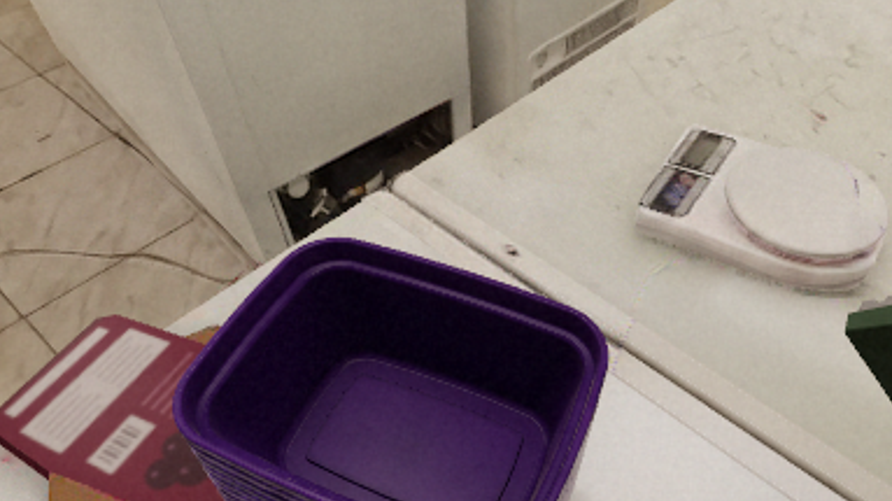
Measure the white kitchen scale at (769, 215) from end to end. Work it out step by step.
Real span ≈ 17.6 cm
Edge pixels: (652, 180), (884, 239)
Apparent span = √((884 − 652)² + (239 − 180)²) = 239 px
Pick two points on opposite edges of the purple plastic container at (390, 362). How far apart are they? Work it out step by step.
Real span ≈ 16.9 cm
Edge pixels: (221, 324), (577, 457)
Apparent span = √((577 − 221)² + (457 − 324)²) = 380 px
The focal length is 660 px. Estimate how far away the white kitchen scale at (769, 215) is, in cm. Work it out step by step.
Distance from the camera = focal length × real span / apparent span = 660 × 17.6 / 239 = 48.6 cm
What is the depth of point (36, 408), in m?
0.41
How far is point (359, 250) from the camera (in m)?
0.33
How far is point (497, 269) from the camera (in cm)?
50.8
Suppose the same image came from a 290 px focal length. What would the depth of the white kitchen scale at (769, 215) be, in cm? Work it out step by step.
Distance from the camera = focal length × real span / apparent span = 290 × 17.6 / 239 = 21.4 cm
